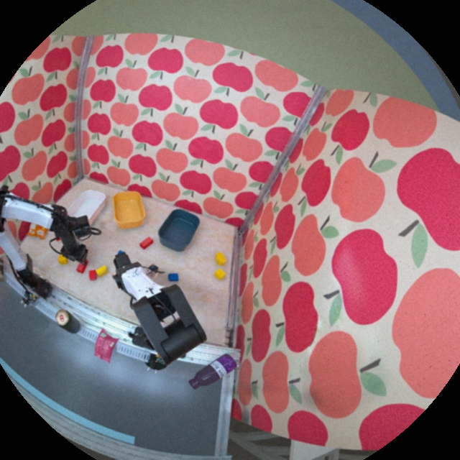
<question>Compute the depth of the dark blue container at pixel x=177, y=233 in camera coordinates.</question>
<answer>93.7 cm.</answer>
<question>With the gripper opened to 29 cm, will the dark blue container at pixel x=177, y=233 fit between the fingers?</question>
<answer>Yes.</answer>
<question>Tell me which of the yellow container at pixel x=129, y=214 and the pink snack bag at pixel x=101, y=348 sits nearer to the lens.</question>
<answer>The pink snack bag.</answer>
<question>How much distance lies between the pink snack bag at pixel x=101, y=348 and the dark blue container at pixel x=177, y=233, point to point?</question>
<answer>66.4 cm.</answer>
